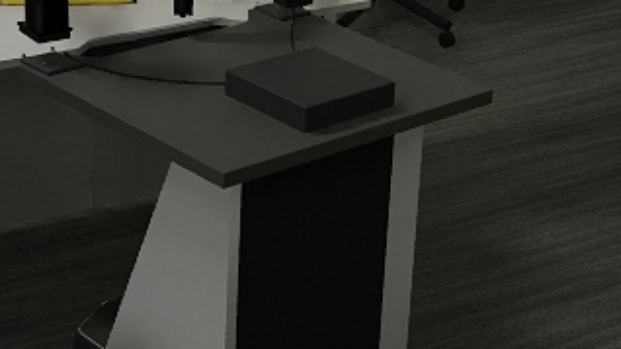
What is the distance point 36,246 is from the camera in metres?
4.575

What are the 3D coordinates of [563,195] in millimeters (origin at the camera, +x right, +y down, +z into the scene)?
(714, 61, 5056)

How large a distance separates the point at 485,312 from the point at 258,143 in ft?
4.093

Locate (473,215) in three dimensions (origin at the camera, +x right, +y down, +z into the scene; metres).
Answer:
(0.446, 0.112, 4.906)

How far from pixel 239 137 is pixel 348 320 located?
55.5cm

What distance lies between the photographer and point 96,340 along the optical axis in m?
3.905

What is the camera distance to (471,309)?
4440mm

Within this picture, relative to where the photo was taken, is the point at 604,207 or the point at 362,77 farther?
the point at 604,207

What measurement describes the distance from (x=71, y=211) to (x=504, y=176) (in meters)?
1.249

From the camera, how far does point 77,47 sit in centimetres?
380.8

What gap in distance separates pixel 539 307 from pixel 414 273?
13.17 inches

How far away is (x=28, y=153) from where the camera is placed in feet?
15.014

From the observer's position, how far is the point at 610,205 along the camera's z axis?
5.021 metres

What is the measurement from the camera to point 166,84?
3.610 m

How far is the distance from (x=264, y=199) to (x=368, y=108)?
0.276 meters

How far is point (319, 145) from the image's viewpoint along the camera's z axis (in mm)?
3386

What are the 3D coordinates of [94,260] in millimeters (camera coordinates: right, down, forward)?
(-538, 214, 4532)

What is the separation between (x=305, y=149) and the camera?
336.4cm

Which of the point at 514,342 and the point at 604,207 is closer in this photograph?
the point at 514,342

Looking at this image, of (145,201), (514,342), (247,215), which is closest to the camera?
(247,215)

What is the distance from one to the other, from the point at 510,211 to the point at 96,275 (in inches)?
46.80

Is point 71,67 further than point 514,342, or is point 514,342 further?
point 514,342

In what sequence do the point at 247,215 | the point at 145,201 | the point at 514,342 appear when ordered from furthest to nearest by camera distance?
1. the point at 145,201
2. the point at 514,342
3. the point at 247,215
